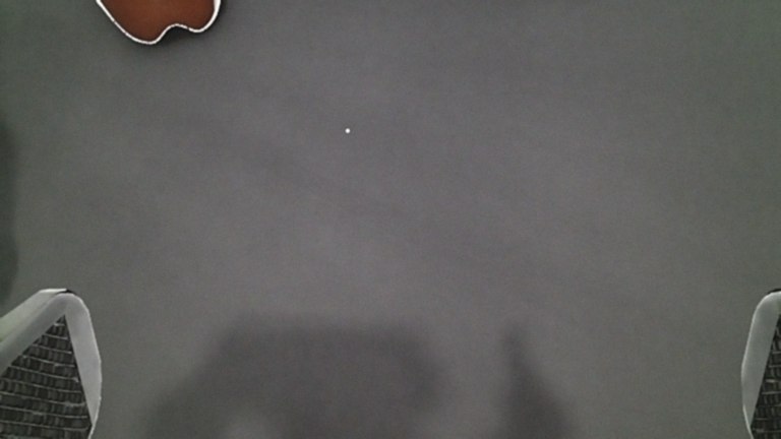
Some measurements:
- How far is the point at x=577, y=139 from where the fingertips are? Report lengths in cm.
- Around 26.5 cm to the point at x=577, y=139.
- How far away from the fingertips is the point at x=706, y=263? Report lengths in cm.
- Estimated at 25.4 cm.
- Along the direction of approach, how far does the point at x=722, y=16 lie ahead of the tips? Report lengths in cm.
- 31.7 cm.
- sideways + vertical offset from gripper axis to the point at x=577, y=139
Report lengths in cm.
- It's 7.3 cm right and 6.5 cm down.
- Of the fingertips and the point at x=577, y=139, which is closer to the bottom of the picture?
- The fingertips are nearer the bottom of the picture than the point at x=577, y=139.
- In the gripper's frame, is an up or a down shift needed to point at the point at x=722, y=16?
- Shift down.
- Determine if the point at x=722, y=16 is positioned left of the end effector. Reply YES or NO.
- NO
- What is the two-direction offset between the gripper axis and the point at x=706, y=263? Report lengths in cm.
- You'd move 12.4 cm right and 10.2 cm down.
